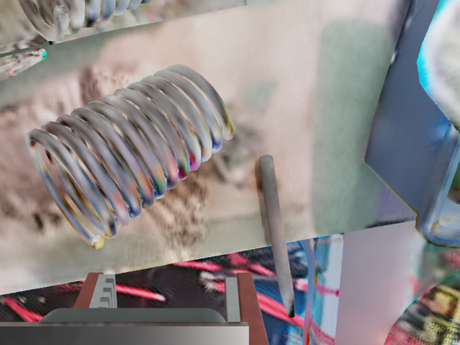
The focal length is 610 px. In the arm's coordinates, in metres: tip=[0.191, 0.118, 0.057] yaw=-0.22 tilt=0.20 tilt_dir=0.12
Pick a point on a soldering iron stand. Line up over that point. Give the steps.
Soldering iron stand: at (133, 138)
Going straight down, the gripper lands at: (137, 170)
Offset right in the picture ~ -0.005 m
Offset up in the picture ~ 0.036 m
Picture right, in the arm's axes = (cos(yaw), sin(yaw)) = (cos(-0.22), sin(-0.22)) = (0.976, -0.218)
Picture up, in the arm's axes = (-sin(yaw), cos(yaw)) = (0.218, 0.976)
Move = offset right * picture right + offset up * picture up = -0.005 * (0.976, -0.218) + 0.036 * (0.218, 0.976) = (0.003, 0.036) m
New position = tip + move = (0.191, 0.118) + (0.003, 0.036) = (0.194, 0.154) m
Length of the move = sqrt(0.003**2 + 0.036**2) = 0.036 m
Lined up already (within 0.02 m)? 0.036 >= 0.02, so no
